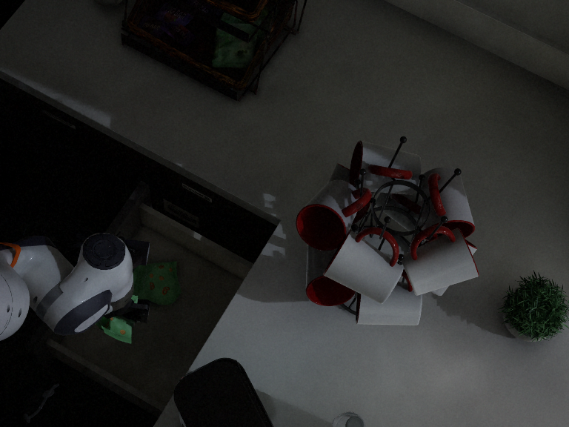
The camera is separated from the hanging mug at (x=445, y=256) by 1.54 meters.
The camera is separated from the spot at pixel (x=507, y=339) by 1.80 meters.
The camera is separated from the drawer at (x=169, y=187) by 2.04 meters.
The camera is separated from the small potted plant at (x=524, y=315) by 1.73 meters.
The camera is separated from the black tiered snack rack at (x=238, y=33) by 1.85 meters.
The camera is separated from the spot at pixel (x=87, y=41) by 2.02 meters.
Weighing the spot at pixel (x=88, y=293) against the spot at pixel (x=561, y=359) for camera distance, the nearer is the spot at pixel (x=88, y=293).
From the look of it, the spot at pixel (x=429, y=333) is 1.80 meters from the camera.
